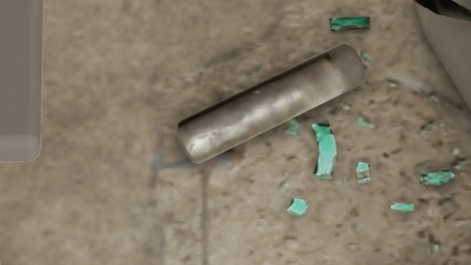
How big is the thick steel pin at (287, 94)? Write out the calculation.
Actual size ≈ 15.5 cm
Endpoints: (181, 146), (360, 59)
Size in the image = √((360 − 181)² + (146 − 59)²) = 199 px
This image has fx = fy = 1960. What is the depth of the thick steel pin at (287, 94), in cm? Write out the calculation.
Depth = focal length × actual size / size in the image = 1960 × 15.5 / 199 = 152.7 cm
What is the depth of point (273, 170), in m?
1.488
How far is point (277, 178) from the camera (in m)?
1.484
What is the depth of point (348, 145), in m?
1.502
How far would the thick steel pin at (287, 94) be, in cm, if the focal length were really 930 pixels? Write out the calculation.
Depth = focal length × actual size / size in the image = 930 × 15.5 / 199 = 72.4 cm
